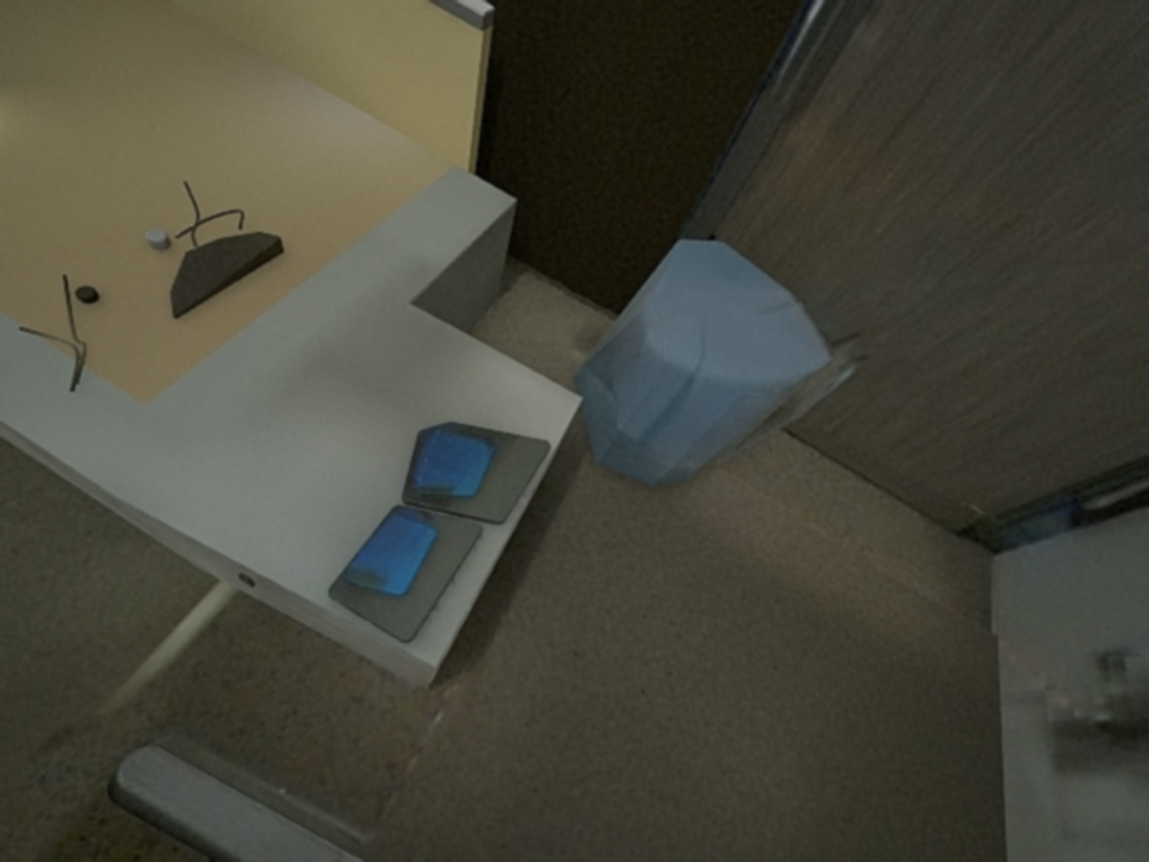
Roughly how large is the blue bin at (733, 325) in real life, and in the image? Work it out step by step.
Real size ≈ 50.3 cm
Edge pixels: (620, 472), (771, 278)
Size in pixels = √((771 − 620)² + (472 − 278)²) = 246 px
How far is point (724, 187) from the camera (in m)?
1.075
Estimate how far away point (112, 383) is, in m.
0.696
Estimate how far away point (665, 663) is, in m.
1.011
